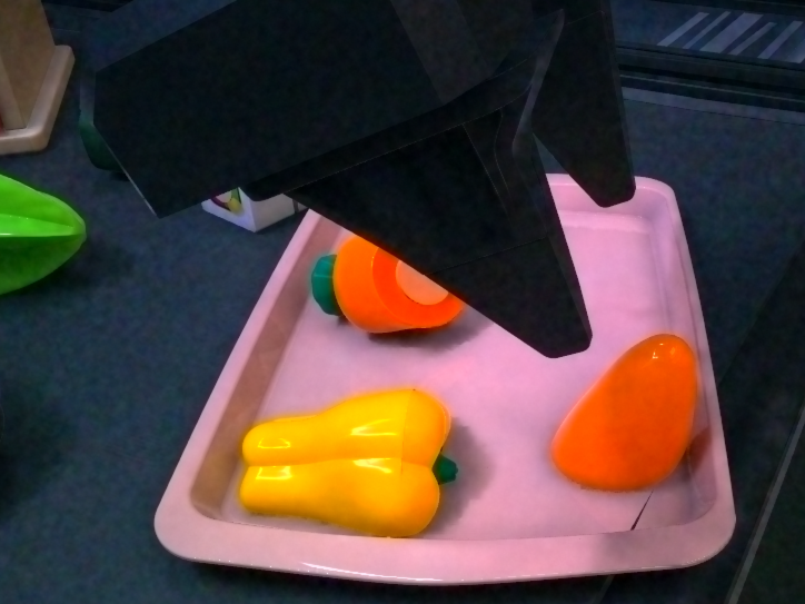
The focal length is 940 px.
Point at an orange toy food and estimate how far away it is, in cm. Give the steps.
Position in the image: (606, 436)
Opposite edges: (582, 484), (694, 359)
Size in pixels = sqrt((694 - 582)^2 + (484 - 359)^2) = 168 px
Actual size ≈ 4.6 cm
Distance = focal length * actual size / size in pixels = 940 * 4.6 / 168 = 25.7 cm
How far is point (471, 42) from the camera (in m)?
0.120
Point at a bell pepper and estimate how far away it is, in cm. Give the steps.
Position in the image: (306, 459)
Opposite edges: (241, 486), (444, 457)
Size in pixels = sqrt((444 - 241)^2 + (486 - 457)^2) = 205 px
Actual size ≈ 5.5 cm
Distance = focal length * actual size / size in pixels = 940 * 5.5 / 205 = 25.2 cm
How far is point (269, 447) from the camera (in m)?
0.254
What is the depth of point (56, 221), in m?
0.349
